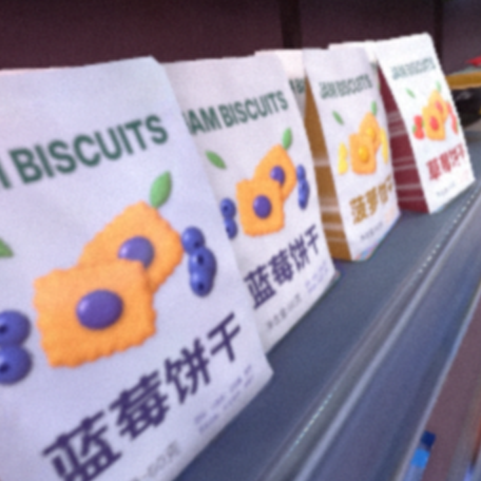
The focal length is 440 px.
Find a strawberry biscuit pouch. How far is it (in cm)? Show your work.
Pixel: (421, 164)
Opposite edges: (410, 36), (438, 209)
Size in pixels = sqrt((438 - 410)^2 + (209 - 36)^2) = 175 px
Real size: about 15.0 cm
Depth = focal length * real size / size in pixels = 440 * 15.0 / 175 = 37.7 cm
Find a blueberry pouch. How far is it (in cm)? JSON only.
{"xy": [8, 280], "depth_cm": 11.7}
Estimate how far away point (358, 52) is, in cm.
32.3
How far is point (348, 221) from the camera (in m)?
0.28
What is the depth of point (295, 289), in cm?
22.9
